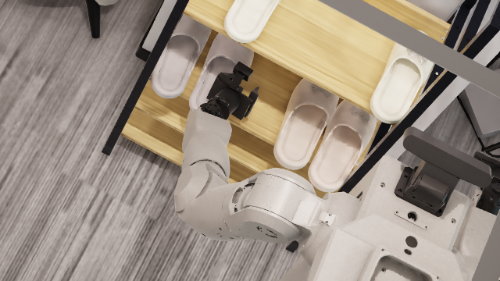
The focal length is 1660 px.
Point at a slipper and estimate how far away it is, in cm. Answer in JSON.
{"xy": [313, 100], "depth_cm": 406.0}
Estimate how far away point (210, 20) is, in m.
3.74
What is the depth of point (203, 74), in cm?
407.5
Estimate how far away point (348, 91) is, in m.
3.77
